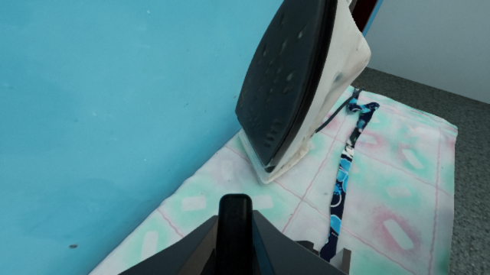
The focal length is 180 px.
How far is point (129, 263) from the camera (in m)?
0.230
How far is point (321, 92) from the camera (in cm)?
18.8
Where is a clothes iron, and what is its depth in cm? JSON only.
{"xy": [295, 108], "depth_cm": 17.5}
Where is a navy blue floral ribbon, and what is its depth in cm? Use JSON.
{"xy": [366, 111], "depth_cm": 39.6}
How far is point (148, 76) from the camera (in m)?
0.196
